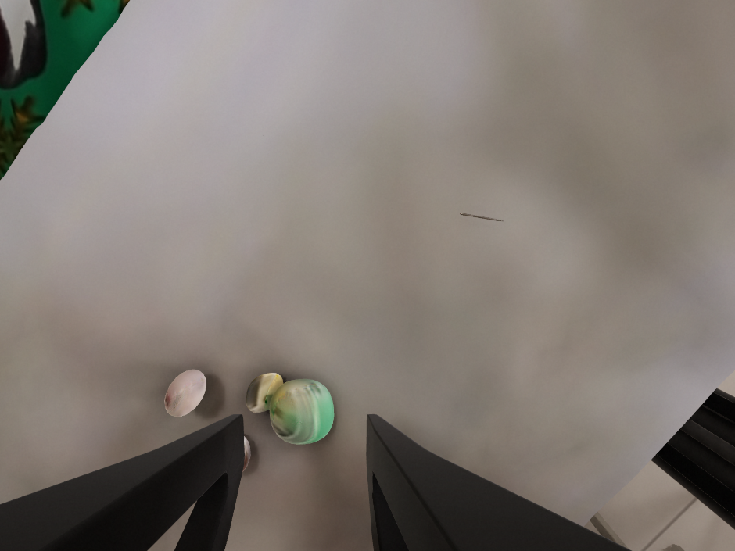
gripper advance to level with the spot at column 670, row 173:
4.0 centimeters
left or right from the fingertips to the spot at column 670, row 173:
right
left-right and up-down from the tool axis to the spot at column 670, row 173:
right: 12.7 centimeters, then up: 7.3 centimeters
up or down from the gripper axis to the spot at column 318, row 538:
down
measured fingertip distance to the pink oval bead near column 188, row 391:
5.8 centimeters
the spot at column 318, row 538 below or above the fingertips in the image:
below
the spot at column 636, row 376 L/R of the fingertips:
right
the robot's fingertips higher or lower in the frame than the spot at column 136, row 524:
higher
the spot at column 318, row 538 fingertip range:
8.9 centimeters
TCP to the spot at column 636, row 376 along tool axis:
4.8 centimeters
